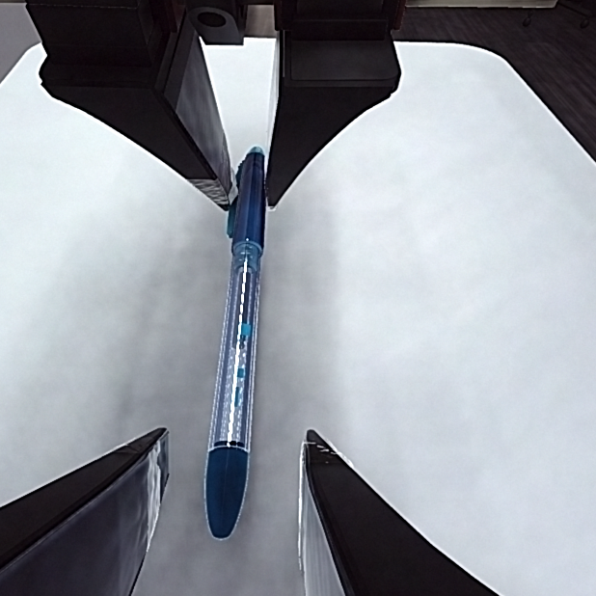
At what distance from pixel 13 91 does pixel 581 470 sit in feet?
1.415

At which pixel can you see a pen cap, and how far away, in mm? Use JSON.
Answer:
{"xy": [242, 215], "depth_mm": 148}

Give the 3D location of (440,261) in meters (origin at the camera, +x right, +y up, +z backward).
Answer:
(0.073, 0.021, -0.203)

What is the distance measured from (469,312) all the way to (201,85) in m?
0.147

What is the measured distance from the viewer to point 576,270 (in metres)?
0.202

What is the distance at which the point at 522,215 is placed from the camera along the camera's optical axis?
0.227m

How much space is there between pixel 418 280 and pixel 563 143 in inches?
7.32

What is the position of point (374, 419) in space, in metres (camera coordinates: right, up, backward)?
(0.029, -0.044, -0.154)

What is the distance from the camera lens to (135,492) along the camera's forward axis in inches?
2.72

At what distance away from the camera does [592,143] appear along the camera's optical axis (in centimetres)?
152.4

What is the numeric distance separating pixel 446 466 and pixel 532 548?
3.1cm

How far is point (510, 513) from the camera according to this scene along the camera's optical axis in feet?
0.449

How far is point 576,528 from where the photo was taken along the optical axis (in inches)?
5.32

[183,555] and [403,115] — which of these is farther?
[403,115]

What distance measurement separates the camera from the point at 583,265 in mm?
204

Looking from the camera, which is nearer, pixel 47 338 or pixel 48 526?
pixel 48 526

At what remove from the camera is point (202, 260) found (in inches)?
7.80

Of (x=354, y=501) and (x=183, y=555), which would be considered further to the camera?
(x=183, y=555)
